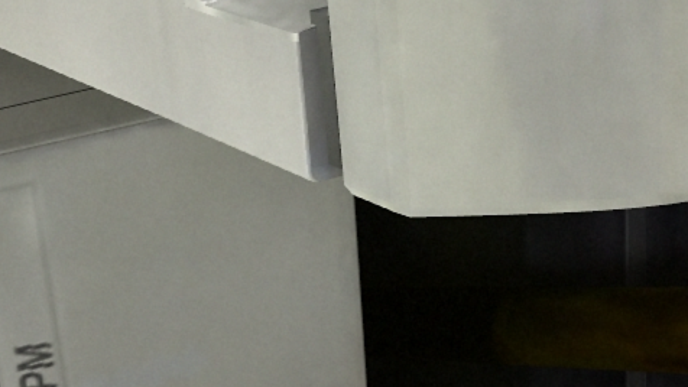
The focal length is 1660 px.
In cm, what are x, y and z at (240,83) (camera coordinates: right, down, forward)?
(-1.3, -1.4, 20.9)

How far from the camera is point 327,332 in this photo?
1.100ft

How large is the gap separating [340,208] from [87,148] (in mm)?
56

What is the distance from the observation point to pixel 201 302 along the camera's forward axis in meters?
0.318

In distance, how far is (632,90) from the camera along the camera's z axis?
0.183 m

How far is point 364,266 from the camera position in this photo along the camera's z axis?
0.480 metres

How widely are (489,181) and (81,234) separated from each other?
0.130m

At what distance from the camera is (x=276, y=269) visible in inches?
12.80

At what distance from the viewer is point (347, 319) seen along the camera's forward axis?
1.106ft

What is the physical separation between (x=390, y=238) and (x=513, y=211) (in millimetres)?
275

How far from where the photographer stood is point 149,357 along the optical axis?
12.41 inches

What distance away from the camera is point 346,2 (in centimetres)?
18.9

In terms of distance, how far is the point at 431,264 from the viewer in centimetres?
45.1

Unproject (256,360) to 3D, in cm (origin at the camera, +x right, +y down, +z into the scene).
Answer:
(-1.7, 3.3, 32.8)

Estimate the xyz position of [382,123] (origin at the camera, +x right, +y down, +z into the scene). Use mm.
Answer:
(4, -8, 190)

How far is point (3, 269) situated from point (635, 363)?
0.140 m
